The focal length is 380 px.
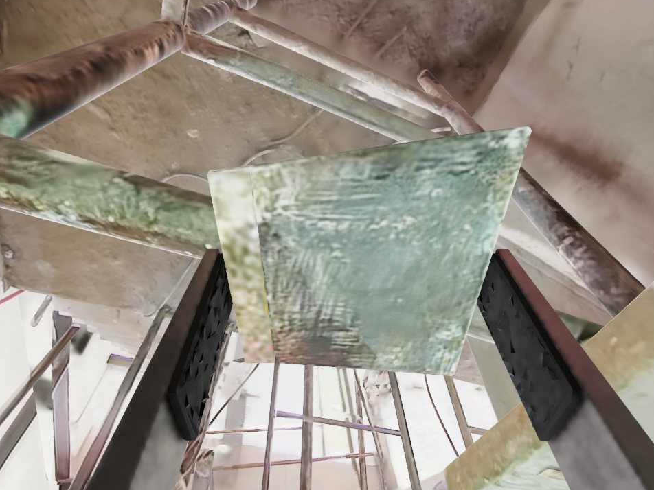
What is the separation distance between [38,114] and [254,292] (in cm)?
24.4

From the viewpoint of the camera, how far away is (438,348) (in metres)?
0.151

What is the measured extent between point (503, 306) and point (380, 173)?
56mm

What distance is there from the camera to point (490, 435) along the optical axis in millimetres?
342

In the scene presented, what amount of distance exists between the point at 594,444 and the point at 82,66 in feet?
1.307

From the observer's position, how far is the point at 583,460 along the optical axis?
0.279 ft

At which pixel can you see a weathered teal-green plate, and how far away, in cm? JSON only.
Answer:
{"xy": [291, 250], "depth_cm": 12.2}

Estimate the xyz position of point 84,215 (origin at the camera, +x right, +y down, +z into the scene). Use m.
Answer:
(-0.137, -0.017, 0.215)

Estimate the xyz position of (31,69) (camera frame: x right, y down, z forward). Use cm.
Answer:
(-21.1, -12.5, 27.1)

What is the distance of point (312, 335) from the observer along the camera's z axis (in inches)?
5.75

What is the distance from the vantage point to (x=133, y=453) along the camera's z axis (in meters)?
0.073

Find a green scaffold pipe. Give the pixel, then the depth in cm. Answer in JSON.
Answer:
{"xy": [23, 188], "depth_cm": 20.5}

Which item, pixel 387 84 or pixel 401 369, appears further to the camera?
pixel 387 84

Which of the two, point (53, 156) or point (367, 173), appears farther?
point (53, 156)

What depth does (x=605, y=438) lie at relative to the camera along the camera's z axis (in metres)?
0.078

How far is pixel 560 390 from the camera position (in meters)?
0.089

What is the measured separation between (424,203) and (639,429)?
7.0 centimetres

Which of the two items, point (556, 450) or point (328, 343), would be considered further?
point (328, 343)

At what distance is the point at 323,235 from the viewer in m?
0.119
